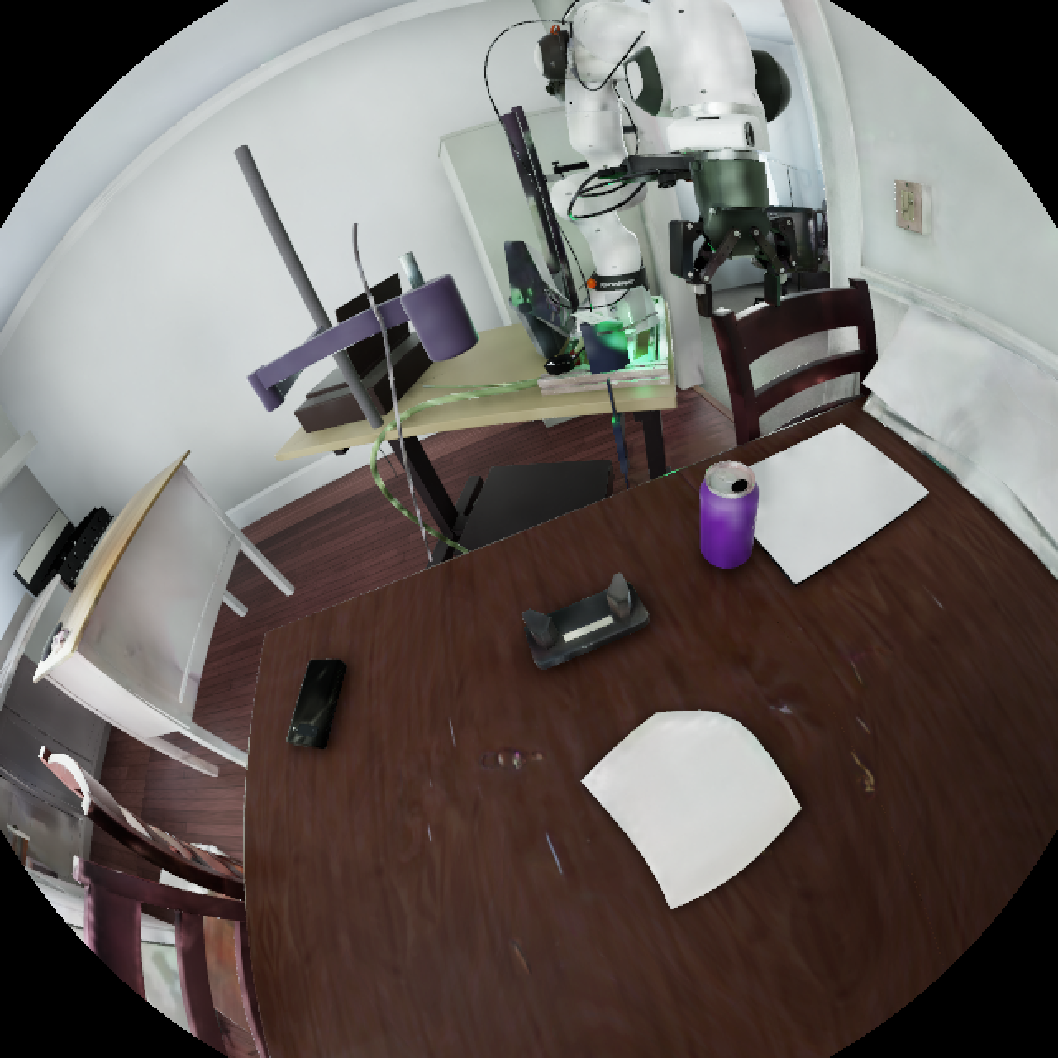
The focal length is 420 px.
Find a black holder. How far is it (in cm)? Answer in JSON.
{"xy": [561, 645], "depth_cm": 45.0}
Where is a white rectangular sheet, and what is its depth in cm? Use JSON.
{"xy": [842, 471], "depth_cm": 49.0}
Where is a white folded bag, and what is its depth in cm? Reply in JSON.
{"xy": [976, 437], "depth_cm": 36.5}
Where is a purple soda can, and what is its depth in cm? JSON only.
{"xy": [734, 500], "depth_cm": 38.4}
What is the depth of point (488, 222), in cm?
147.7
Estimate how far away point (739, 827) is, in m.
0.269
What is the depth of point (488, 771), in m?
0.383
